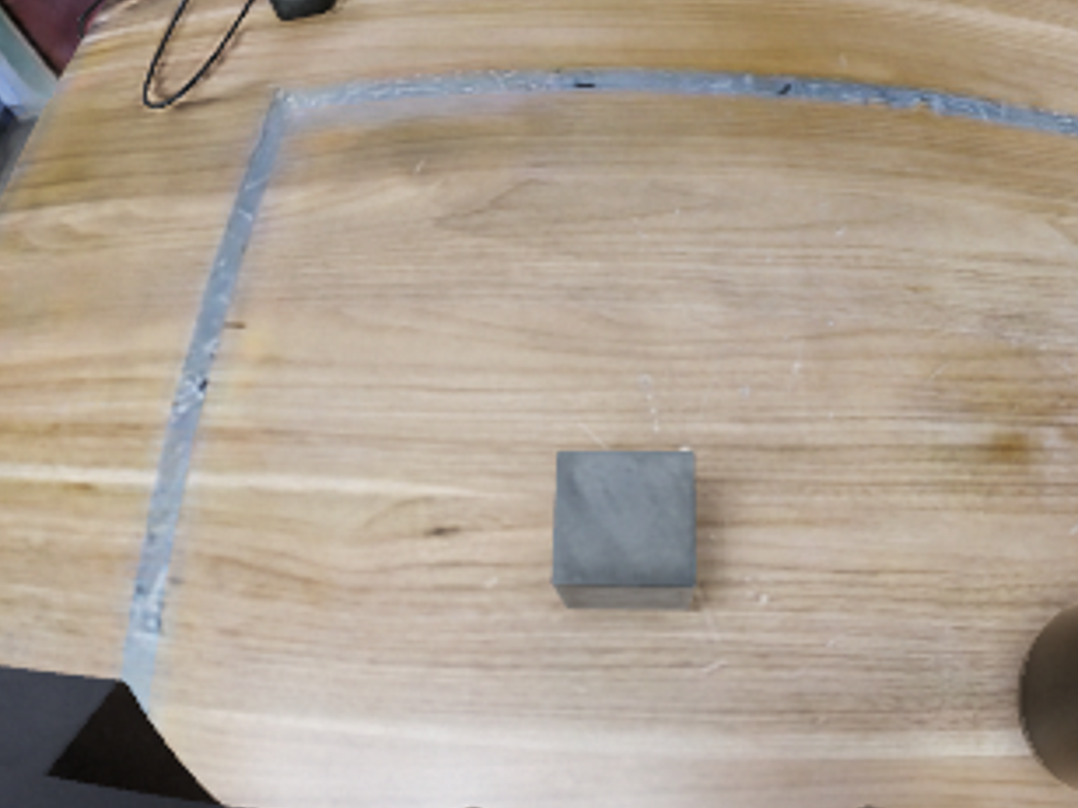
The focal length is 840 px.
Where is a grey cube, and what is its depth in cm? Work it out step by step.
Pixel: (617, 519)
Endpoints: (623, 452), (623, 607)
Apparent size = 607 - 452 = 155 px
Real size: about 6.1 cm
Depth = focal length * real size / apparent size = 840 * 6.1 / 155 = 33.1 cm
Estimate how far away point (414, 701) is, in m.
0.335
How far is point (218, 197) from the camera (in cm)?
41.4
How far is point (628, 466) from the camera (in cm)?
31.1
